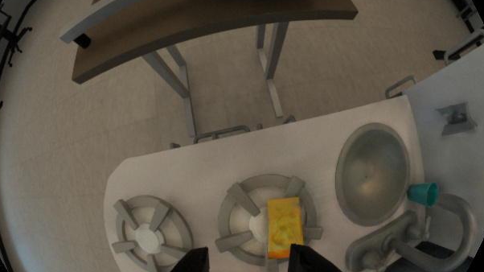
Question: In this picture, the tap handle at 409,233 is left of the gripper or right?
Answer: Right for the tap handle at 409,233.

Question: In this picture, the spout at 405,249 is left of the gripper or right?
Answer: Right for the spout at 405,249.

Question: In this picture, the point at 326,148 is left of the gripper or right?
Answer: Right for the point at 326,148.

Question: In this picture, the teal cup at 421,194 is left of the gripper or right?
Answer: Right for the teal cup at 421,194.

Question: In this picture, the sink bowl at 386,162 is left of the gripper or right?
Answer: Right for the sink bowl at 386,162.

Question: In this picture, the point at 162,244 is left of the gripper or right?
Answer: Left for the point at 162,244.

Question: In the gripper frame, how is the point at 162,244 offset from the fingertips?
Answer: Go 0.110 meters left, 0.059 meters down and 0.111 meters forward.

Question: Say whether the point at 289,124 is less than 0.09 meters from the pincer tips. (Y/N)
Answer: N

